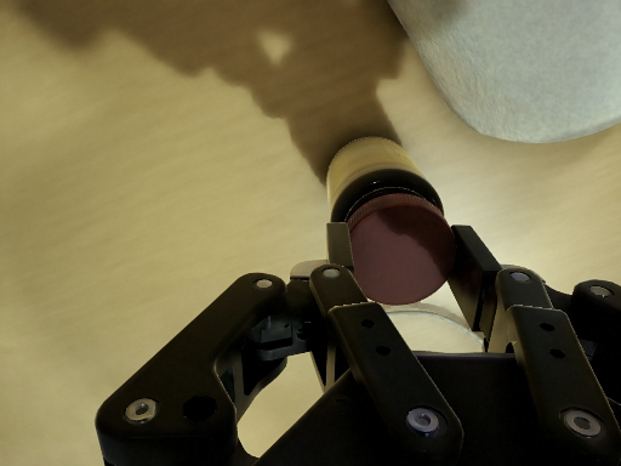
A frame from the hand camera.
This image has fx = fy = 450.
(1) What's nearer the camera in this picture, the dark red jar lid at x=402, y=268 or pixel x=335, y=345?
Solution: Pixel x=335, y=345
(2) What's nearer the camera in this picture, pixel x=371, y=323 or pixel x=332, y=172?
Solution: Pixel x=371, y=323
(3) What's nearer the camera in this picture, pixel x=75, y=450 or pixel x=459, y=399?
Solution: Pixel x=459, y=399
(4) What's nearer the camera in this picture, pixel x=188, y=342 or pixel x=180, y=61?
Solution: Pixel x=188, y=342
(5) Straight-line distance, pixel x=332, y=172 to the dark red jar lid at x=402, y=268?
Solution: 0.076 m
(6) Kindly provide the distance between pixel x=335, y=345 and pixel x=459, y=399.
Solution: 0.028 m
